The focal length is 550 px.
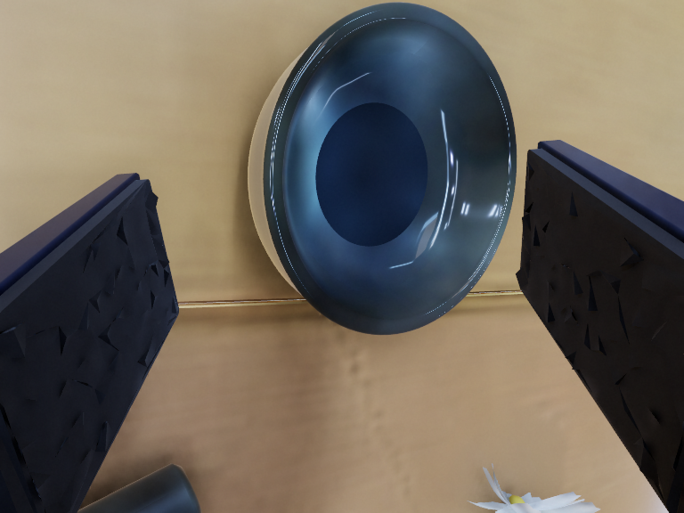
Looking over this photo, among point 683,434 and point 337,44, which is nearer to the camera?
point 683,434

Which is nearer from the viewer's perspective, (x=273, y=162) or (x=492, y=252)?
(x=273, y=162)

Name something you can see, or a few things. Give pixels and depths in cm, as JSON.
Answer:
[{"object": "dark bowl", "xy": [387, 93], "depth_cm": 16.9}, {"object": "white flower", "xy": [516, 506], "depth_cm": 22.9}]

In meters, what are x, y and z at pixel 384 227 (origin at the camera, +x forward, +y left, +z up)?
(0.176, -0.014, 0.009)

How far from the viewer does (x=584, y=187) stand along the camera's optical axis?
0.068 metres

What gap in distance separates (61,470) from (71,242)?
2.5cm

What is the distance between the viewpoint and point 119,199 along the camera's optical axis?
3.11 inches

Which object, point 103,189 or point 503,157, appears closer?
point 103,189

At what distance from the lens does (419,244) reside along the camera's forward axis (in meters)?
0.183

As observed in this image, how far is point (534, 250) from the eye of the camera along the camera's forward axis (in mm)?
88

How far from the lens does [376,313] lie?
6.26 inches

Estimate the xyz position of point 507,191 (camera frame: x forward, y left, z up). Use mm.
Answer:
(180, -54, 21)

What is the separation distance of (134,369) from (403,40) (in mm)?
119

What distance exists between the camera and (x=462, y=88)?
0.172 m

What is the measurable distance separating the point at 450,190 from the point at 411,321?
50 millimetres

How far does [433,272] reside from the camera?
0.178 m

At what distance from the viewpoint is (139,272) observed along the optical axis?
81mm
